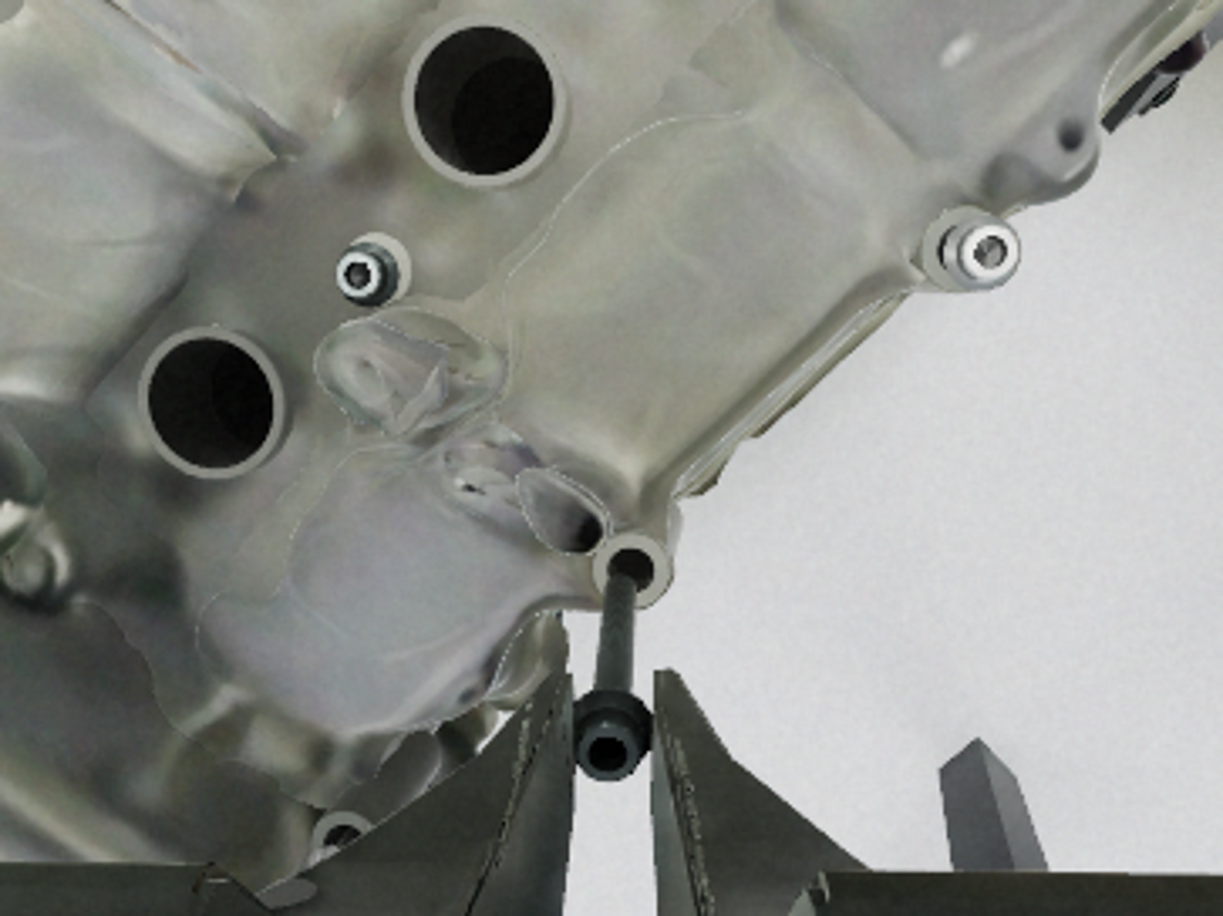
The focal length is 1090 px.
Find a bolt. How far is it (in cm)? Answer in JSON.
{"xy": [988, 264], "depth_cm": 17.3}
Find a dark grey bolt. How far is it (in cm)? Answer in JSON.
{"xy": [628, 729], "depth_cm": 13.8}
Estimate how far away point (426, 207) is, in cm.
21.2
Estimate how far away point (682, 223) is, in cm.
18.6
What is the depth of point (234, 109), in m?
0.196
